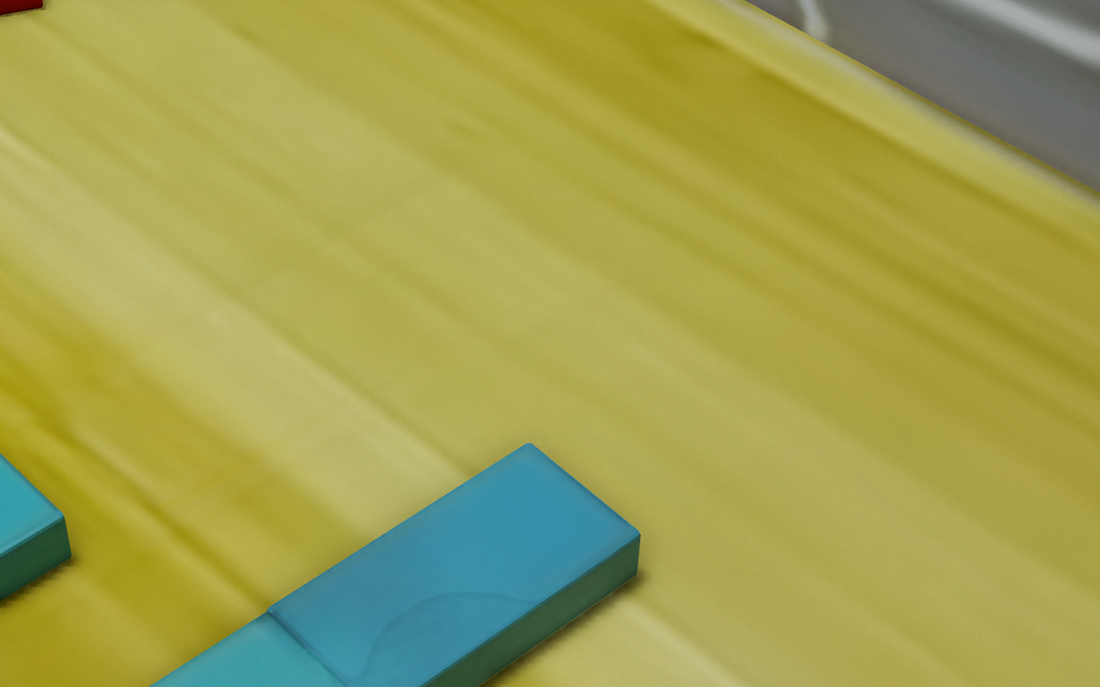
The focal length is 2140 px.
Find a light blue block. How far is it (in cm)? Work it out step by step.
Location: (553, 546)
Endpoints: (415, 513), (511, 663)
Size in the image = √((511 − 415)² + (663 − 513)²) = 178 px
Physical size ≈ 3.1 cm
Depth = focal length × physical size ÷ size in the image = 2140 × 3.1 ÷ 178 = 37.3 cm
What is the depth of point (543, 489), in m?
0.367
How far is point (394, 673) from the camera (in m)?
0.338
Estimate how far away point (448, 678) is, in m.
0.341
